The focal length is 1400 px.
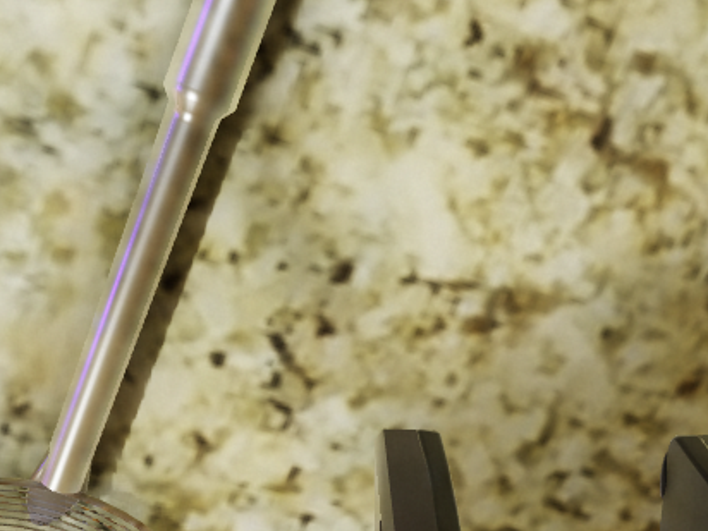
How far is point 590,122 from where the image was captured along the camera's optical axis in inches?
14.07

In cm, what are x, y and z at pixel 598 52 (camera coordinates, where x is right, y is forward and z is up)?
(6.1, 35.1, 5.3)

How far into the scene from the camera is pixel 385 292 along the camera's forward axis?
36.4 centimetres

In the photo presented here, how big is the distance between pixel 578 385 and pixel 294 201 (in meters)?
0.10

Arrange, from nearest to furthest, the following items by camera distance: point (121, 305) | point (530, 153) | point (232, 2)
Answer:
1. point (232, 2)
2. point (121, 305)
3. point (530, 153)

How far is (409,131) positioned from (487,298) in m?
0.05

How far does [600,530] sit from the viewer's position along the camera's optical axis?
1.315 ft

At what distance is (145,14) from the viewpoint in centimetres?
32.9

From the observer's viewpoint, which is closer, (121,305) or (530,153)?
(121,305)

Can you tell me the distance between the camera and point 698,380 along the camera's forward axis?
0.39m

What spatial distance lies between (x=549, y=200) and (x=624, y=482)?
90 millimetres

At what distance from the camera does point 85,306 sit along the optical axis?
35.1cm

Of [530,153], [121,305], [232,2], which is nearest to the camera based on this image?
[232,2]

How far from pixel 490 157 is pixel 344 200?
0.04 metres

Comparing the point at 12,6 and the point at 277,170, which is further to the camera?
the point at 277,170

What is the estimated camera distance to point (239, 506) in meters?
0.38

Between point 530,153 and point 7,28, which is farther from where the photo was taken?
point 530,153

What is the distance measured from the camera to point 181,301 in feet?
1.17

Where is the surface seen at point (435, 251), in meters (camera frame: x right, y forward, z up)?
(0.021, 0.362, 0.004)

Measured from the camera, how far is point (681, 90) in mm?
358

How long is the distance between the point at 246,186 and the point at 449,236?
2.14 inches

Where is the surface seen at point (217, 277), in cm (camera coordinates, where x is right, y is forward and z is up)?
(-3.5, 35.5, -0.3)

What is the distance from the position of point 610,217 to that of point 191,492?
0.13 m
